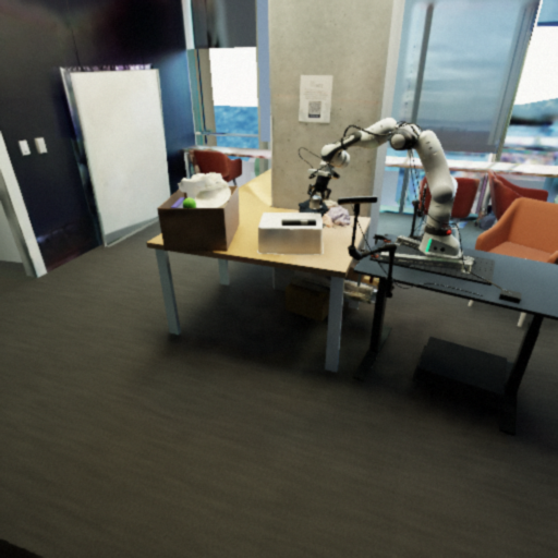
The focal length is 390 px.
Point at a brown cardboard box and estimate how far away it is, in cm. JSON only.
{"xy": [181, 232], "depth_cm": 223.0}
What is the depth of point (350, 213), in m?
2.827
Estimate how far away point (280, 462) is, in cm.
186.8
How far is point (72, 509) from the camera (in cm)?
167.5
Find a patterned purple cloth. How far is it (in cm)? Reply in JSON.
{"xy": [342, 219], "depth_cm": 261.6}
